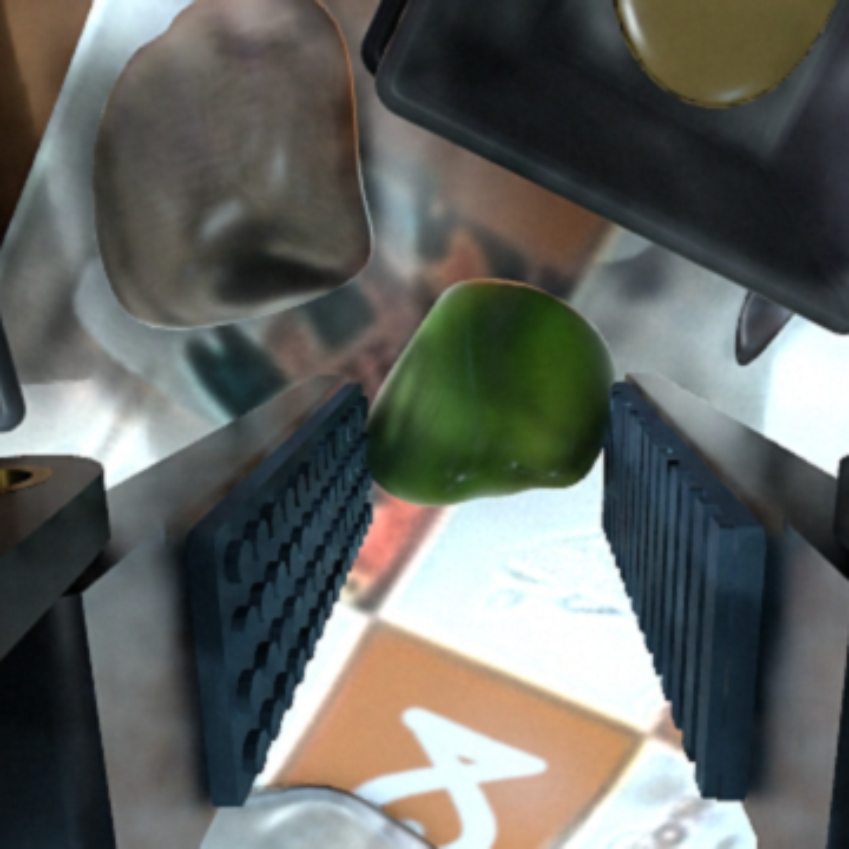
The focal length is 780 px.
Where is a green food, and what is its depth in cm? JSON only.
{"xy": [498, 413], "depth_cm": 9.8}
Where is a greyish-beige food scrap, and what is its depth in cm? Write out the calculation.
Position in the image: (175, 185)
Opposite edges: (92, 178), (358, 143)
Apparent size = √((358 - 92)² + (178 - 143)²) = 268 px
Physical size ≈ 3.9 cm
Distance from the camera = focal length × physical size / apparent size = 780 × 3.9 / 268 = 11.4 cm
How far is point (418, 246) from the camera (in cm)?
12.7
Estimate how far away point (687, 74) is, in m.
0.10
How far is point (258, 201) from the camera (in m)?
0.11
